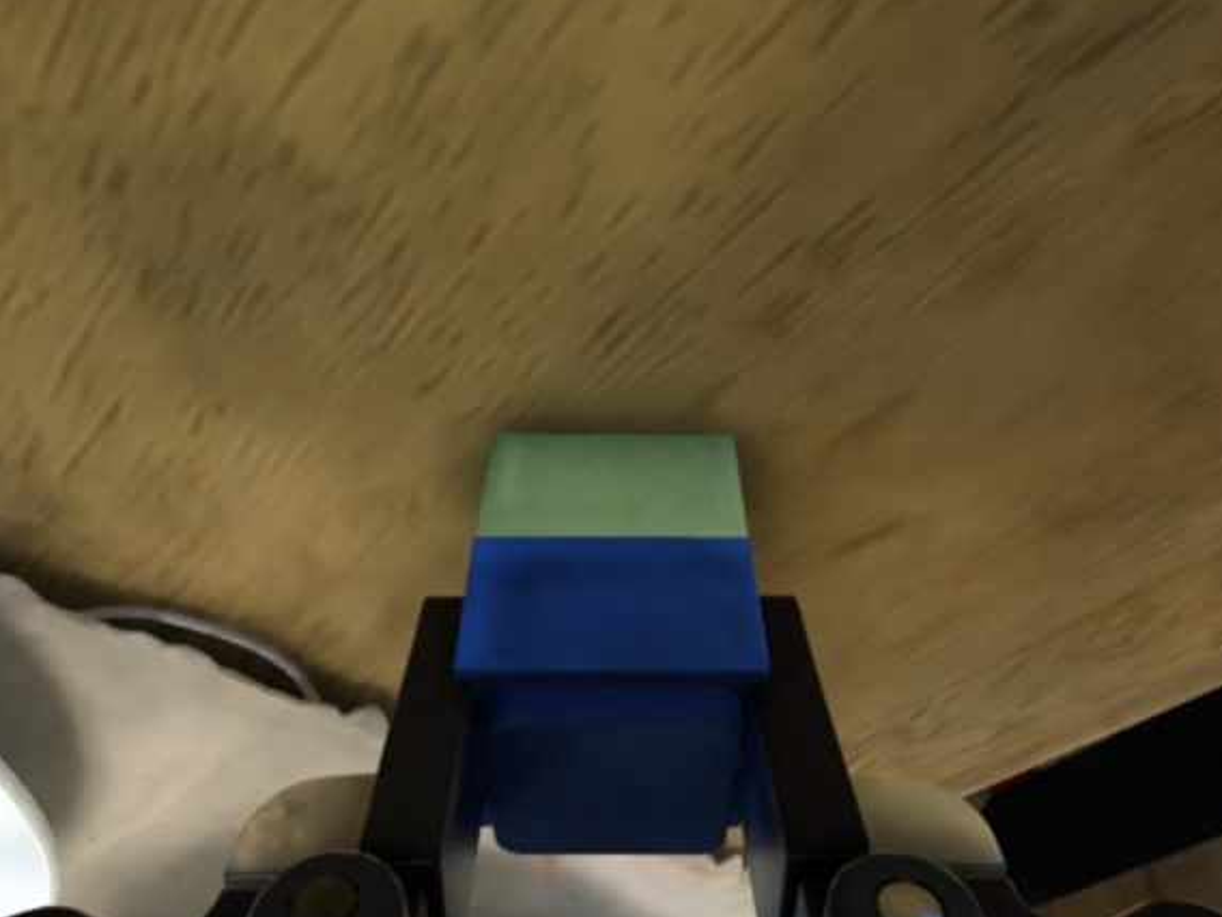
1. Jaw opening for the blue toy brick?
I'd say 2.9 cm.
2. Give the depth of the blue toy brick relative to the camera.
Its depth is about 9.8 cm.
